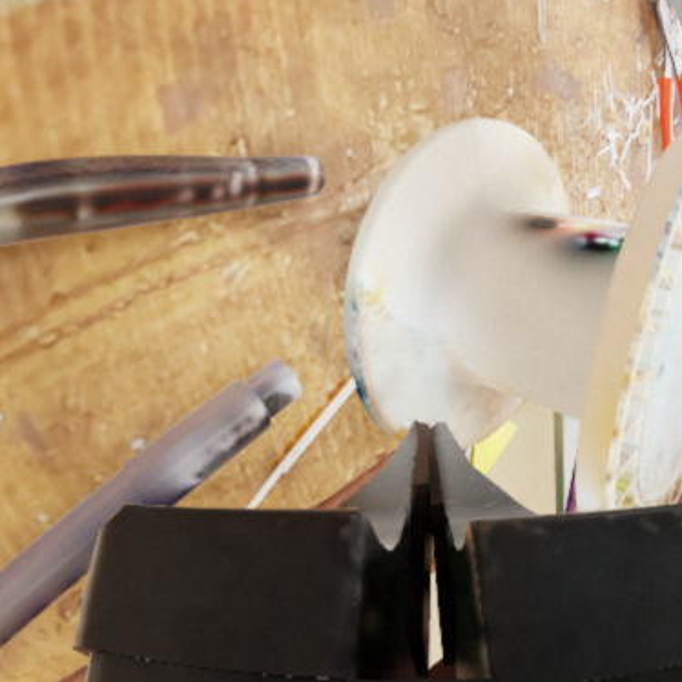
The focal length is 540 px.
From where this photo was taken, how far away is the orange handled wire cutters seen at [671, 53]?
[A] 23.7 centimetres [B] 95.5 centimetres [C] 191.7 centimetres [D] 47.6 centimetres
[A] 23.7 centimetres
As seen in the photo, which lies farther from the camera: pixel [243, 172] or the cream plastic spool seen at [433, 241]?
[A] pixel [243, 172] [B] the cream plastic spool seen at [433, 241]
[B] the cream plastic spool seen at [433, 241]
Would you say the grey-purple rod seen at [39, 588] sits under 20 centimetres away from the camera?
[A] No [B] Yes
[B] Yes
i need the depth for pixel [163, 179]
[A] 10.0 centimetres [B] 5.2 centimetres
[A] 10.0 centimetres
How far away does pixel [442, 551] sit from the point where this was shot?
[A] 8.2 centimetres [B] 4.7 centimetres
[A] 8.2 centimetres
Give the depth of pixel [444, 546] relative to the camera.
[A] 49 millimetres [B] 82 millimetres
[B] 82 millimetres
